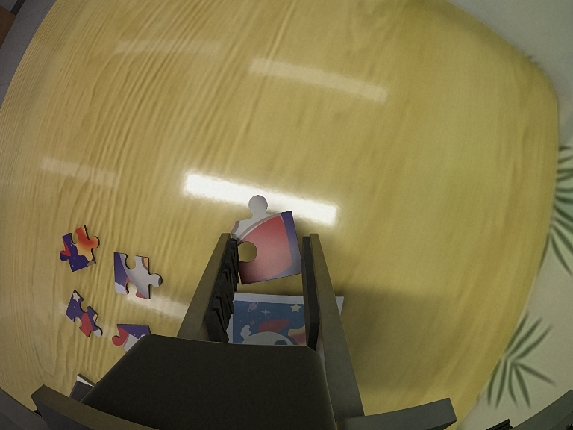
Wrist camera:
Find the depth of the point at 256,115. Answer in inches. Close to 6.3 in.
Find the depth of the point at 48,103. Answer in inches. Close to 6.2 in.
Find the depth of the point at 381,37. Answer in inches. Close to 6.3 in.
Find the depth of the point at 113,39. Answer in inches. Close to 6.2 in.
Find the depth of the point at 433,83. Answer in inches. Close to 6.3 in.
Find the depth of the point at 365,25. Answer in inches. Close to 6.2 in.
